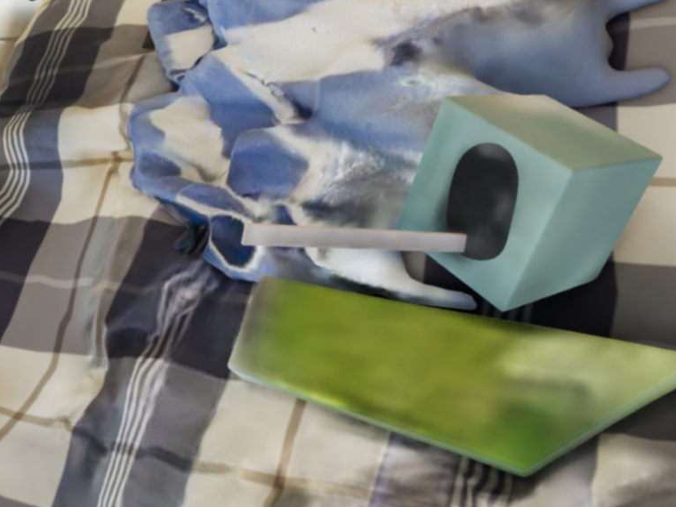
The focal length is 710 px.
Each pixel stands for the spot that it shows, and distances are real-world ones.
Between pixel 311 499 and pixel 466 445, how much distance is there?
120 millimetres

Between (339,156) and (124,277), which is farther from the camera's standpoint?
(124,277)

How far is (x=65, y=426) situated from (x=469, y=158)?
0.439 meters

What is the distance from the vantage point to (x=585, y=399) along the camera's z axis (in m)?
0.481

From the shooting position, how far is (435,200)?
0.513 m

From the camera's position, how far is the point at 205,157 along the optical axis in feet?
2.455

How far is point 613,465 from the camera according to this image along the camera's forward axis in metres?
0.467

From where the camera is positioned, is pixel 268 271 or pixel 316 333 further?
pixel 268 271

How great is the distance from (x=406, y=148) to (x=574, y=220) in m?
0.164

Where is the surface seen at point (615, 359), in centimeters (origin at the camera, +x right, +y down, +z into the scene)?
(18.9, 7.3, 48.8)

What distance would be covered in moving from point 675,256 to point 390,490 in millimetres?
287

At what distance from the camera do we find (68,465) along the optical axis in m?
0.640

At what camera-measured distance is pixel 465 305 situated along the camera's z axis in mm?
560

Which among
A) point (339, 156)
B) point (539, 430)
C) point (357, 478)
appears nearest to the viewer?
point (539, 430)

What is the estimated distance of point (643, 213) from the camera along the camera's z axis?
58.4 cm

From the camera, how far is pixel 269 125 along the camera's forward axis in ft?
2.366

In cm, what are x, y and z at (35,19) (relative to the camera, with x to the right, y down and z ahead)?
(-42.4, -32.8, 100.2)

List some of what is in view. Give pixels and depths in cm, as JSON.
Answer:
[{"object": "green box", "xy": [479, 370], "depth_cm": 51.4}, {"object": "teal box", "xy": [502, 220], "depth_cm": 47.3}]
